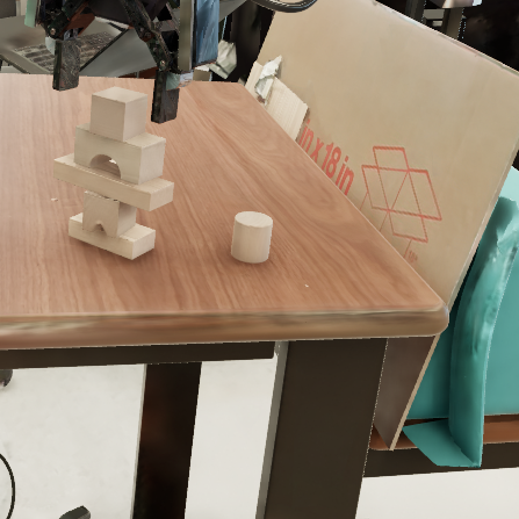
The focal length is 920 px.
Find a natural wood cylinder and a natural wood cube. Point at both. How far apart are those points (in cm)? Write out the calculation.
Natural wood cylinder: at (254, 251), depth ≈ 68.3 cm
Natural wood cube: at (108, 121), depth ≈ 65.1 cm
Offset across the image ≈ 14.2 cm
Depth offset = 68.3 - 65.1 = 3.2 cm
Total distance = √(offset across the image² + depth offset²) = √(14.2² + 3.2²) = 14.6 cm
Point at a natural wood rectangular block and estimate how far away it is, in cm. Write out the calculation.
Pixel: (135, 239)
Opposite edges: (68, 228), (154, 246)
Span in pixels = √((154 - 68)² + (246 - 228)²) = 88 px
Actual span ≈ 6.6 cm
Distance = focal length · actual span / span in pixels = 920 · 6.6 / 88 = 69.0 cm
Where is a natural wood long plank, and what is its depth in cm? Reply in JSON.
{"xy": [150, 194], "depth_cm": 64.2}
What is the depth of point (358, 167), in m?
0.881
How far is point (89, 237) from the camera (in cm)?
68.7
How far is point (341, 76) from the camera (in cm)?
97.3
